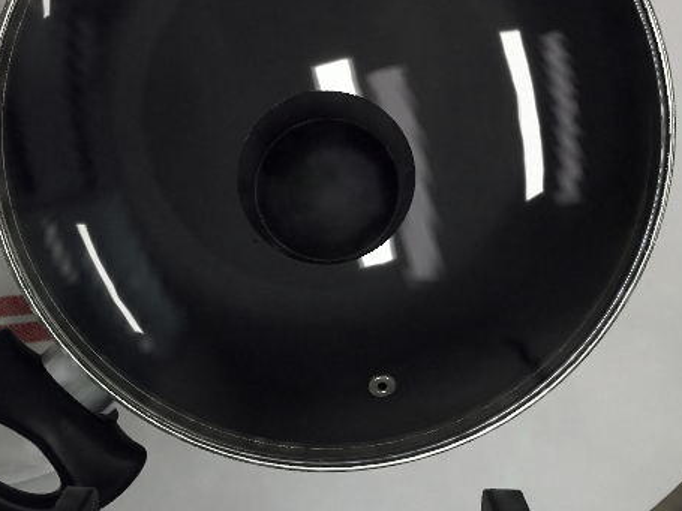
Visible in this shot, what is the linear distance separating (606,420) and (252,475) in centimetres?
18.8

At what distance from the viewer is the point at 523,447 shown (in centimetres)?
48.0

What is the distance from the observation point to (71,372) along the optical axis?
35.1cm

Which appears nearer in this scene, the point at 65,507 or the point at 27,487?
the point at 65,507

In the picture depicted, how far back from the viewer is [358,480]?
1.588 ft

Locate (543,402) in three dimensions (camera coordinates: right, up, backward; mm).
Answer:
(105, -76, -473)

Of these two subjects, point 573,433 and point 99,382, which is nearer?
point 99,382

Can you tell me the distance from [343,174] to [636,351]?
25.5 cm

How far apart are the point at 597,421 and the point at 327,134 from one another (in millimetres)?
276

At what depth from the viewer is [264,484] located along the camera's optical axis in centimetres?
48.4

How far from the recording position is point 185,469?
48.0 cm

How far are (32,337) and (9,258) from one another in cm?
12.7

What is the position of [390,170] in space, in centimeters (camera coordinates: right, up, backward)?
(1.5, 2.6, -27.6)

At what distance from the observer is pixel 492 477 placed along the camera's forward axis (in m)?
0.48

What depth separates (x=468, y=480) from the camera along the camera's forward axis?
0.48 meters

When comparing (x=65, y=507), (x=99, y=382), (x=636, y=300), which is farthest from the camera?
(x=636, y=300)

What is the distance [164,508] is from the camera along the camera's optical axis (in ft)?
1.60
